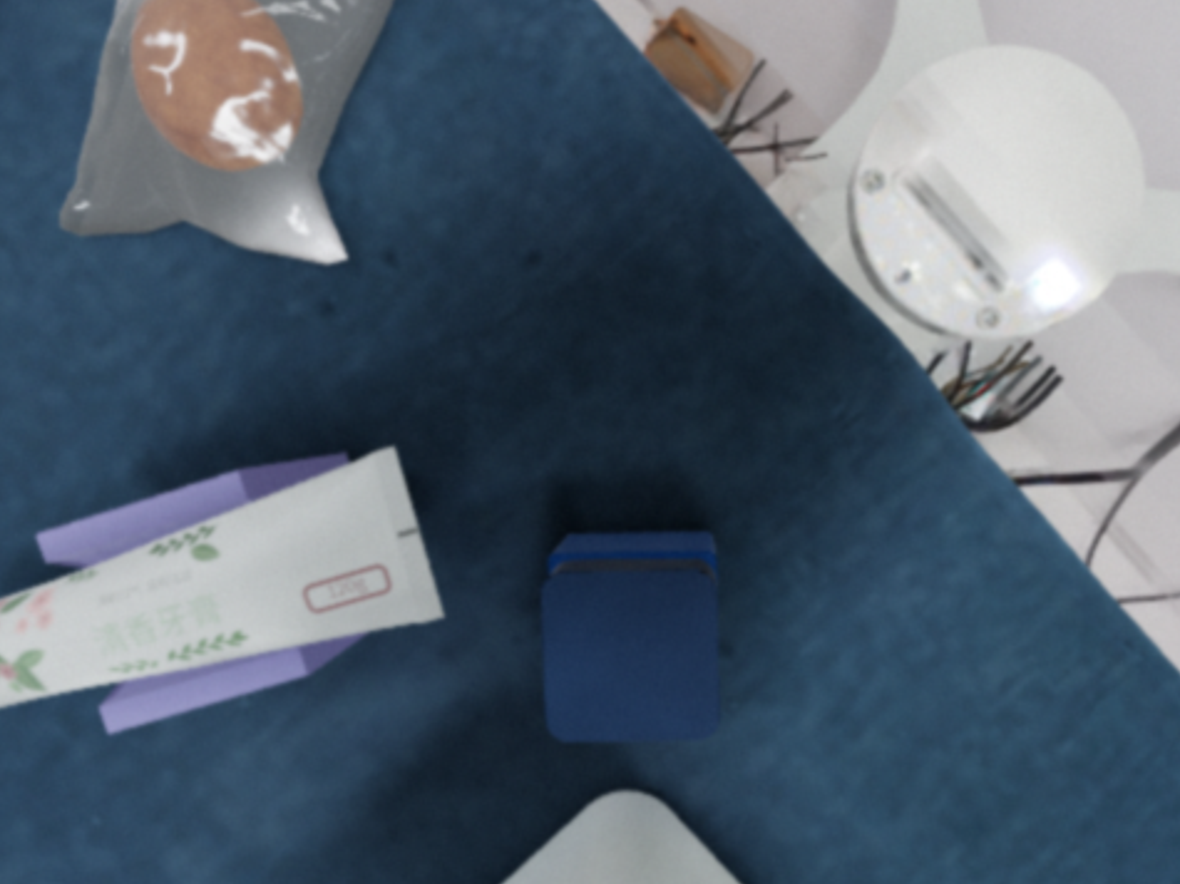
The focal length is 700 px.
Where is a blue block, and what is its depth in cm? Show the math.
Position in the image: (627, 649)
Opposite edges: (627, 534), (632, 742)
Size in pixels = √((632 − 627)² + (742 − 534)²) = 208 px
Actual size ≈ 7.7 cm
Distance = focal length × actual size ÷ size in pixels = 700 × 7.7 ÷ 208 = 25.9 cm
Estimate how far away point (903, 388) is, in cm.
28.7
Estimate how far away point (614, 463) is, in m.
0.292
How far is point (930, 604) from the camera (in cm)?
29.3
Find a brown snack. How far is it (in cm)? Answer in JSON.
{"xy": [227, 38], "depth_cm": 25.5}
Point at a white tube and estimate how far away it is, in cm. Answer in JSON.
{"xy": [334, 554], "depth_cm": 22.0}
